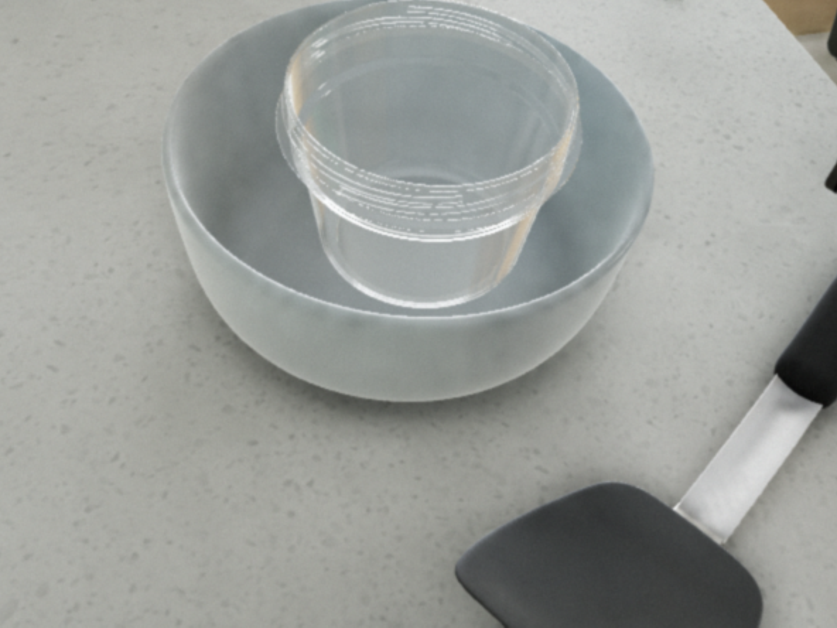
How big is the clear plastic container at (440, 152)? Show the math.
Real size: about 11.6 cm
Opposite edges: (335, 269), (496, 11)
Apparent size = sqrt((496 - 335)^2 + (269 - 11)^2) = 304 px
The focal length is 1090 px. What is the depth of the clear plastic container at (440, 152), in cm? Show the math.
Depth = focal length * real size / apparent size = 1090 * 11.6 / 304 = 41.6 cm
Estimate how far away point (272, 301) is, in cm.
33.9
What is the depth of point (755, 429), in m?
0.394
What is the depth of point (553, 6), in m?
0.581
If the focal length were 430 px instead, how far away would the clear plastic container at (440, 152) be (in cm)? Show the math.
Depth = focal length * real size / apparent size = 430 * 11.6 / 304 = 16.4 cm
